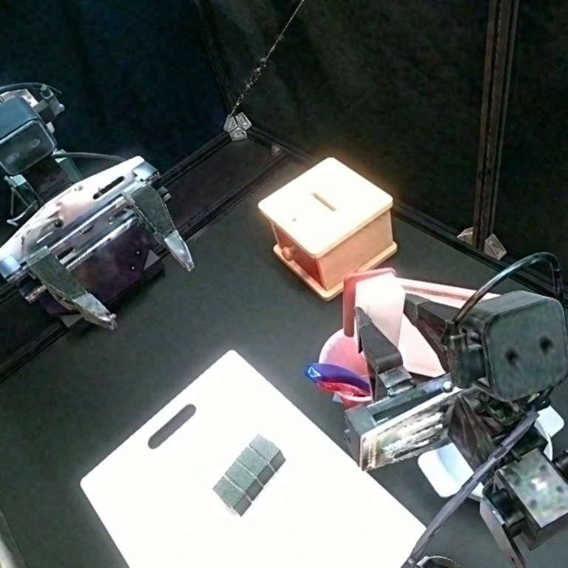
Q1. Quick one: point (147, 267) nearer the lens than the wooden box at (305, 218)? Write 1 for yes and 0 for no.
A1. 0

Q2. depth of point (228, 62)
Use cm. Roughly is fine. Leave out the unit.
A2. 102

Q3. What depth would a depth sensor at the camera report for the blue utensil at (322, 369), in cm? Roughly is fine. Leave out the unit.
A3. 56

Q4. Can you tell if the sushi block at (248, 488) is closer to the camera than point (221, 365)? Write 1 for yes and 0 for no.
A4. 1

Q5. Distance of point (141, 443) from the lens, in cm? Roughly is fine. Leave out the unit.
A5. 70

